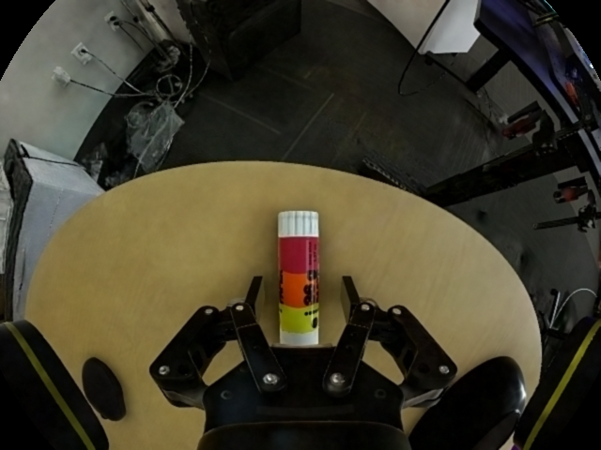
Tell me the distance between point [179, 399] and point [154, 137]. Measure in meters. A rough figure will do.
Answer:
Taking depth into account, point [179, 399] and point [154, 137] are 1.12 metres apart.
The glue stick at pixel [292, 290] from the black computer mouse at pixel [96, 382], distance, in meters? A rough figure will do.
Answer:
The glue stick at pixel [292, 290] and the black computer mouse at pixel [96, 382] are 0.27 metres apart.
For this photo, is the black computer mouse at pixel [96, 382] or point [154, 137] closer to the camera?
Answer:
The nearer to the camera, of the black computer mouse at pixel [96, 382] and point [154, 137], is the black computer mouse at pixel [96, 382].
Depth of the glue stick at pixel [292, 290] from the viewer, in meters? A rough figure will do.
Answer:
The camera sees the glue stick at pixel [292, 290] at a depth of 0.15 metres.
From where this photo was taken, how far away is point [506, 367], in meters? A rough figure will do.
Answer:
Along the camera's viewing axis, point [506, 367] is 0.15 metres out.
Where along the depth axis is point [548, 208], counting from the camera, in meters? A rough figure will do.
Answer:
The camera is separated from point [548, 208] by 0.94 metres.
